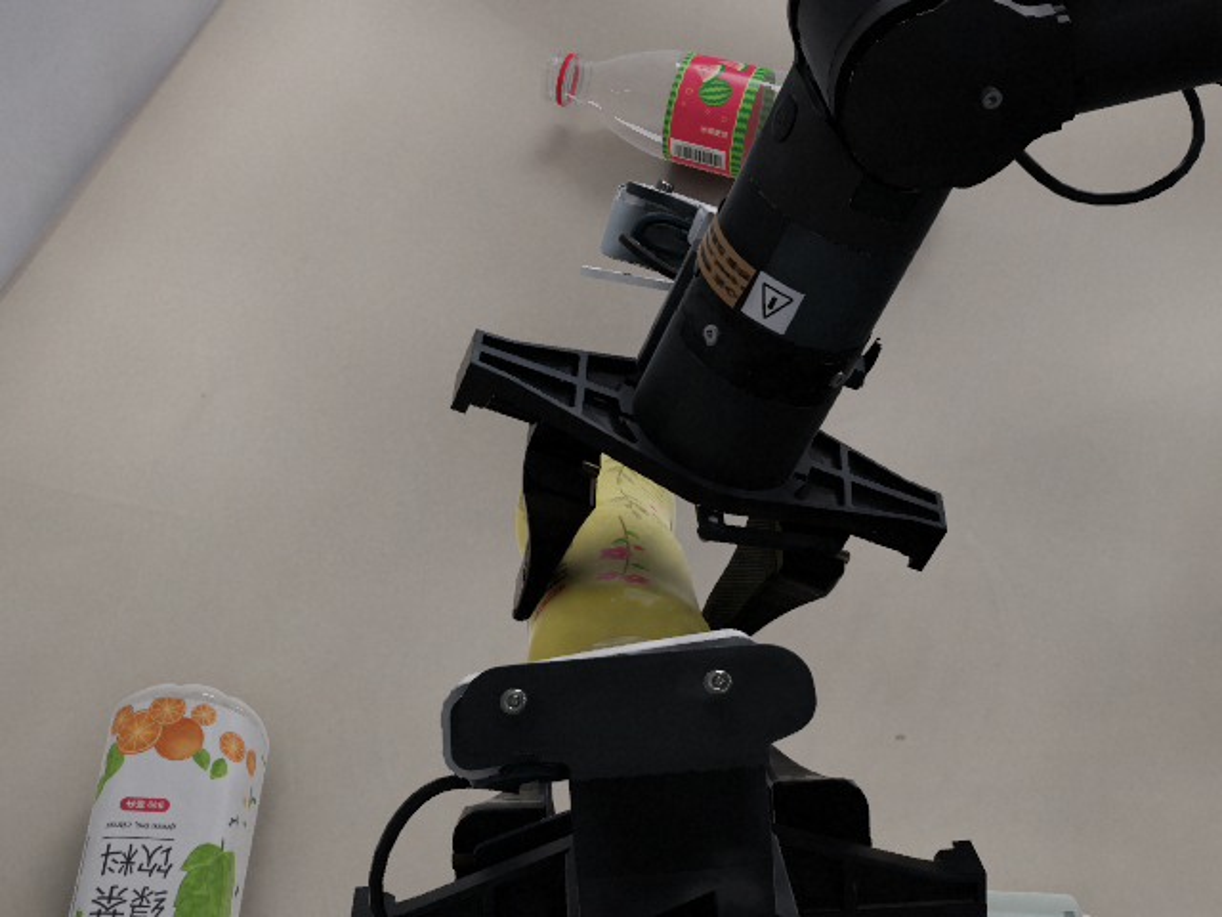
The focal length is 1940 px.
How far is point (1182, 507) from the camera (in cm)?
95.5
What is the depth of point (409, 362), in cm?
101.0
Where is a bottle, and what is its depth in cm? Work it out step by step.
Location: (165, 864)
Endpoints: (95, 793), (255, 822)
Span in the image = sqrt((255 - 95)^2 + (822 - 793)^2) = 163 px
Actual span ≈ 6.8 cm
Distance = focal length * actual span / span in the image = 1940 * 6.8 / 163 = 80.9 cm
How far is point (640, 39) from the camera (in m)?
1.17
